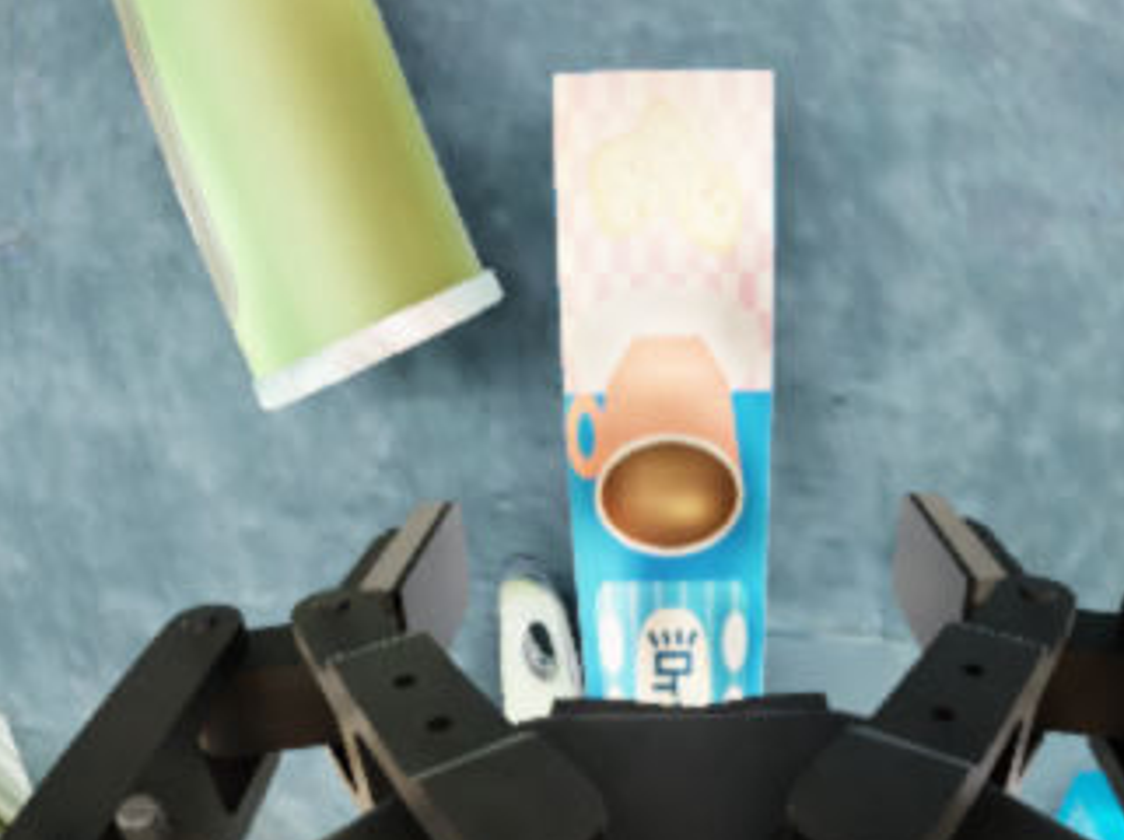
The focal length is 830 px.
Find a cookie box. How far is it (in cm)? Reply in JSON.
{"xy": [670, 348], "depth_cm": 20.2}
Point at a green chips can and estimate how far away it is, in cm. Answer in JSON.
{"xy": [288, 89], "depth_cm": 16.4}
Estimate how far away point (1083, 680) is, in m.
0.100
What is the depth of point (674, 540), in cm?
21.8
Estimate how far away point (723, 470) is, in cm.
21.1
